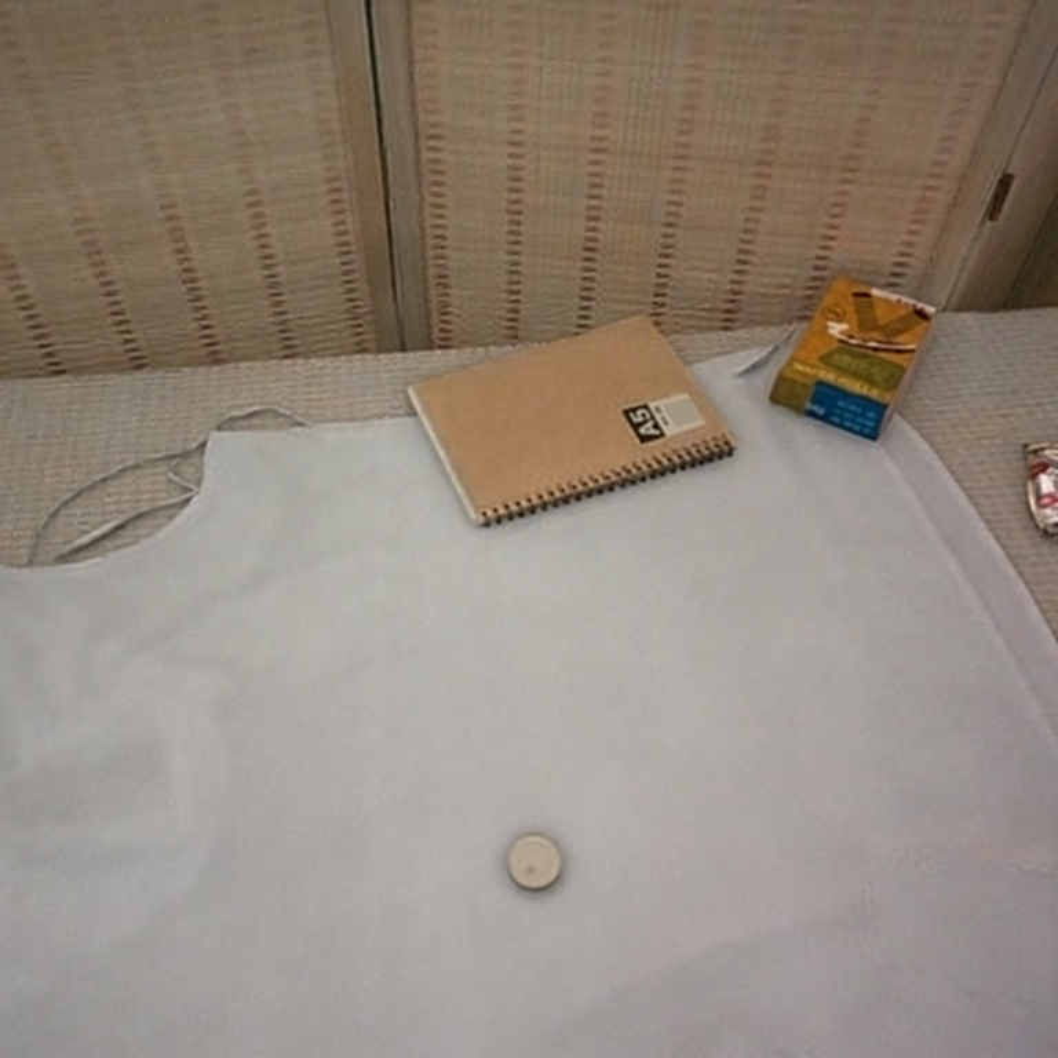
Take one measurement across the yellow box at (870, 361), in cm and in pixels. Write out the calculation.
True size ≈ 8.8 cm
Edge pixels: (804, 335), (910, 378)
Size in pixels = sqrt((910 - 804)^2 + (378 - 335)^2) = 114 px
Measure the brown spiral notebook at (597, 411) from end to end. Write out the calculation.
True size ≈ 21.2 cm
Edge pixels: (440, 458), (696, 383)
Size in pixels = sqrt((696 - 440)^2 + (458 - 383)^2) = 267 px
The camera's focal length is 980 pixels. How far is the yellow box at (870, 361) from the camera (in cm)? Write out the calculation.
Distance from the camera = focal length * true size / size in pixels = 980 * 8.8 / 114 = 75.6 cm
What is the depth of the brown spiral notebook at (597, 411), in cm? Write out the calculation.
Distance from the camera = focal length * true size / size in pixels = 980 * 21.2 / 267 = 77.8 cm
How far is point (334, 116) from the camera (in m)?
0.761
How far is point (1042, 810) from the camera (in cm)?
56.9
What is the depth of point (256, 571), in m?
0.661
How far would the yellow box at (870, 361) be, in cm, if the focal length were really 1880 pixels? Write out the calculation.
Distance from the camera = focal length * true size / size in pixels = 1880 * 8.8 / 114 = 145.1 cm
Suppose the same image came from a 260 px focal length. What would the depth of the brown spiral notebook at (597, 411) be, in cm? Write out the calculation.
Distance from the camera = focal length * true size / size in pixels = 260 * 21.2 / 267 = 20.6 cm
